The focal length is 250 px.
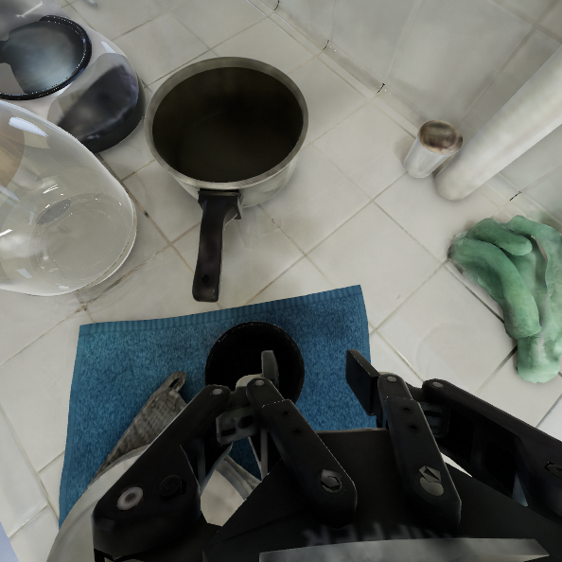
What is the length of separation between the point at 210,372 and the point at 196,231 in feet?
0.553

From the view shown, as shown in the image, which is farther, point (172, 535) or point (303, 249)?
point (303, 249)

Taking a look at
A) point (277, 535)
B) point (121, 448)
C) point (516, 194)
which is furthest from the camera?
point (516, 194)

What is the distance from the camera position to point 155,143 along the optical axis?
0.265 m

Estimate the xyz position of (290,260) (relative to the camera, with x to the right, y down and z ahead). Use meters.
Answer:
(0.011, -0.023, 0.283)

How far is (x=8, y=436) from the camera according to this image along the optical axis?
23.4 centimetres

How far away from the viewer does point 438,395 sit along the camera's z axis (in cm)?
10.5

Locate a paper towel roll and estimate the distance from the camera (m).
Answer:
(549, 84), 0.182 m

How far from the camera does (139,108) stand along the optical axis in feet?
1.061

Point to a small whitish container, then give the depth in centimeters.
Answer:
[420,160], 28.7 centimeters

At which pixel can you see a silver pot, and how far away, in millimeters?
(235, 106), 330 millimeters

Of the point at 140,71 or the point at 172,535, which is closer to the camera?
the point at 172,535

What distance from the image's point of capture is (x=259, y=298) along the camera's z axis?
0.271m

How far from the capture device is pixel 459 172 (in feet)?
0.889

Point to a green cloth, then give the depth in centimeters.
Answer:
(541, 307), 24.8 centimeters

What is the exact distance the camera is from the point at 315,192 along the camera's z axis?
30.6 cm

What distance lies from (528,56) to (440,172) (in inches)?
4.29

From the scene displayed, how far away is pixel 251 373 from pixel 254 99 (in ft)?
1.099

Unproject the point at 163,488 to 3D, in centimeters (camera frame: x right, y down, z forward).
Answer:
(-2.9, 5.1, 6.0)

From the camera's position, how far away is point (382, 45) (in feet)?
1.027

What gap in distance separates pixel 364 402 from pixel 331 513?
0.279 ft
